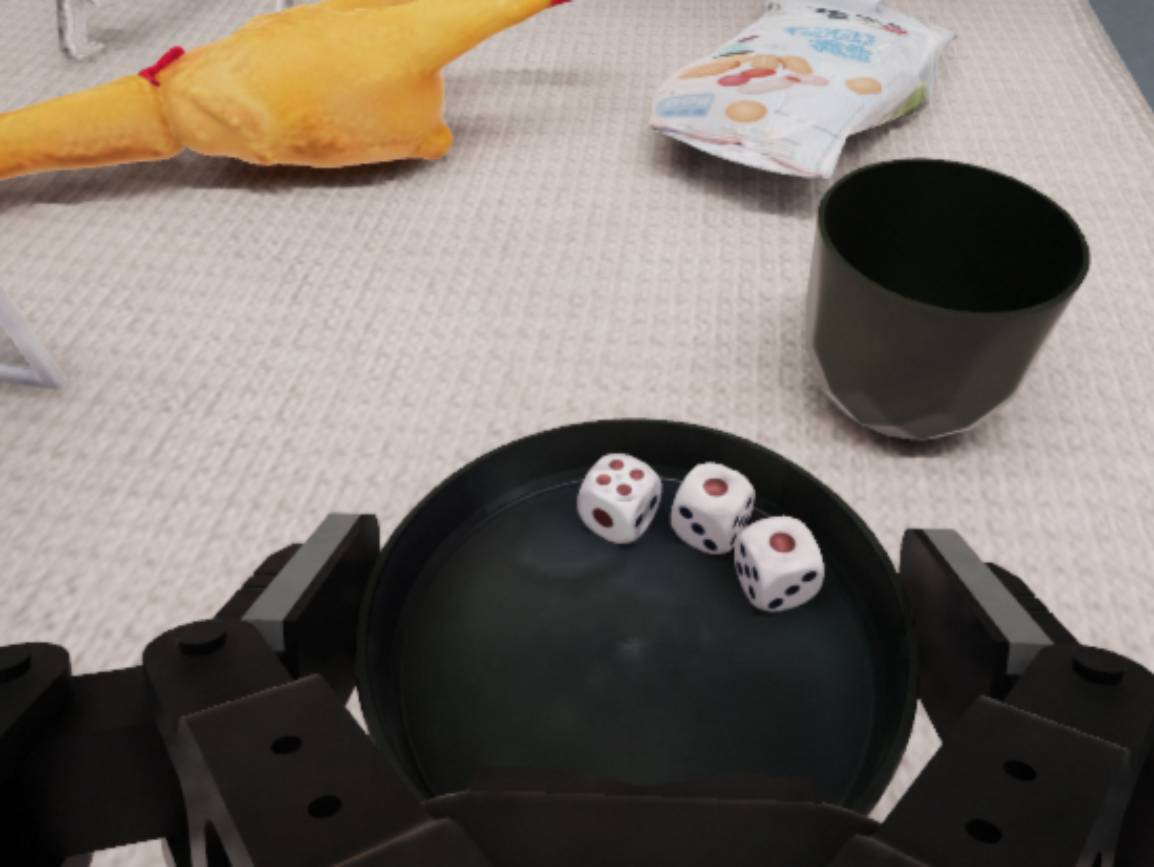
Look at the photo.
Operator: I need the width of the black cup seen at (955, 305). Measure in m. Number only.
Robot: 0.072
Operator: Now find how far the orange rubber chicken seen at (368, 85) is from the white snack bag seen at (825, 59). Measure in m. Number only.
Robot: 0.195
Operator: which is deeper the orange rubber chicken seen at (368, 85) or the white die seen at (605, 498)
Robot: orange rubber chicken
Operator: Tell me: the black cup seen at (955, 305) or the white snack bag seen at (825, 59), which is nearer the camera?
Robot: black cup
